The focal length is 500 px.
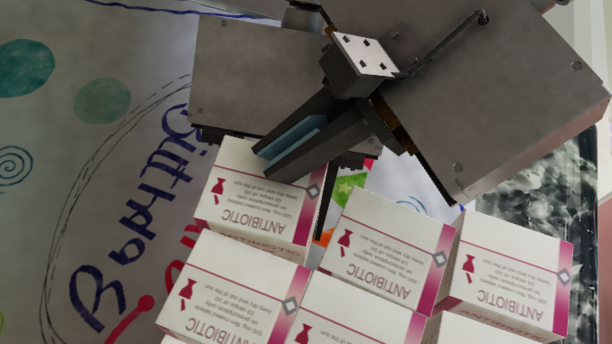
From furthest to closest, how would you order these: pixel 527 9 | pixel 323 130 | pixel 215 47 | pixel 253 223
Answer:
pixel 215 47 → pixel 253 223 → pixel 323 130 → pixel 527 9

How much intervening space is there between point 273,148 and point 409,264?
0.104 m

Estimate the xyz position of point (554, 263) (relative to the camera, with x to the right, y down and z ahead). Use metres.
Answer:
(0.150, 0.054, 0.301)

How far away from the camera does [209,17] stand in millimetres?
361

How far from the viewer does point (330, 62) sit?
0.775 feet

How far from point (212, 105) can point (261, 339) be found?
7.10 inches

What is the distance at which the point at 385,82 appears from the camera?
252 millimetres

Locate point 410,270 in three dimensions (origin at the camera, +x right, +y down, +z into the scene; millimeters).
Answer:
(61, 57, 295)

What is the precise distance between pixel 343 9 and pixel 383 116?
0.066 m

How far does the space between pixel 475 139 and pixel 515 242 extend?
108mm

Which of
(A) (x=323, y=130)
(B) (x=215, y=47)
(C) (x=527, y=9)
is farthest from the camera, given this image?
(B) (x=215, y=47)

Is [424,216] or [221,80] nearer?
[424,216]

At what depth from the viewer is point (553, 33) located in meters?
0.221

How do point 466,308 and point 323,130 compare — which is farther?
point 466,308

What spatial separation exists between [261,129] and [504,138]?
20.1 cm

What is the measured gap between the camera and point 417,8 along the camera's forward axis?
25.1 centimetres

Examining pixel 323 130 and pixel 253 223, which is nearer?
pixel 323 130

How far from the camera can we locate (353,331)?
0.915 feet

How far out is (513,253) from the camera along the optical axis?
0.302 metres

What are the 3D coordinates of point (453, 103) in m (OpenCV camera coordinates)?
(0.071, -0.034, 0.236)

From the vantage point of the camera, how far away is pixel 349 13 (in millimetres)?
267

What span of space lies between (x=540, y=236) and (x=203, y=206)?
206mm

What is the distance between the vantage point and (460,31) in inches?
9.03
